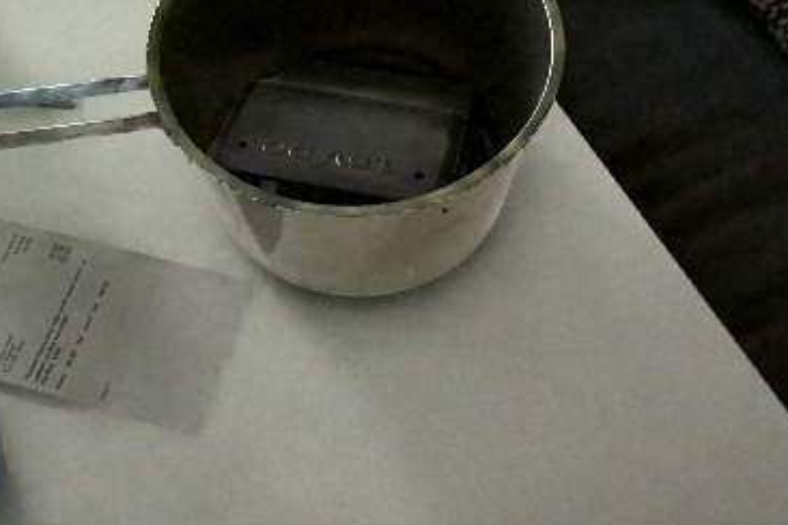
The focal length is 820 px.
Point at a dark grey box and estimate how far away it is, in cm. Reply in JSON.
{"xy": [416, 143], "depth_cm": 34.7}
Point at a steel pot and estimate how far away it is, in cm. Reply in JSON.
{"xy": [377, 13], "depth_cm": 44.0}
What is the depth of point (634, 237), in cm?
40.6
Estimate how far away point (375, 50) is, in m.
0.46
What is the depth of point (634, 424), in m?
0.36
